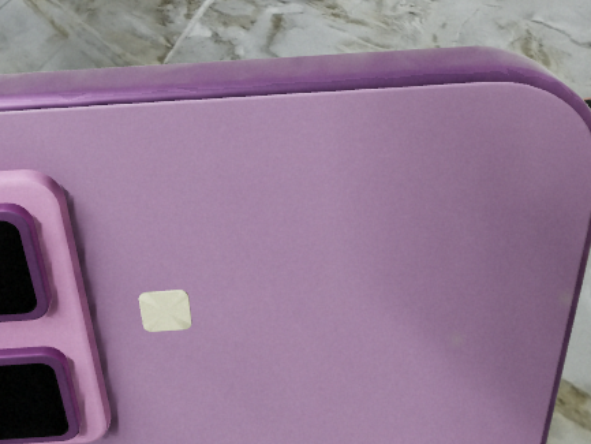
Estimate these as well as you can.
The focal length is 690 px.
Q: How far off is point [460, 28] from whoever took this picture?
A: around 21.7 in
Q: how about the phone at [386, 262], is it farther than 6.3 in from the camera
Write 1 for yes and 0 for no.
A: 0
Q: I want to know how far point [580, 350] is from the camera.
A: around 15.6 in
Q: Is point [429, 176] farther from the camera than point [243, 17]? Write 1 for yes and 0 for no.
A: 0
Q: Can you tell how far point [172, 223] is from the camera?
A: around 2.4 in
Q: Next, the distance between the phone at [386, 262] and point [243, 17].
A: around 20.1 in
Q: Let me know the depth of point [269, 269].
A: around 2.6 in
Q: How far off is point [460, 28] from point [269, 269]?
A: around 20.8 in
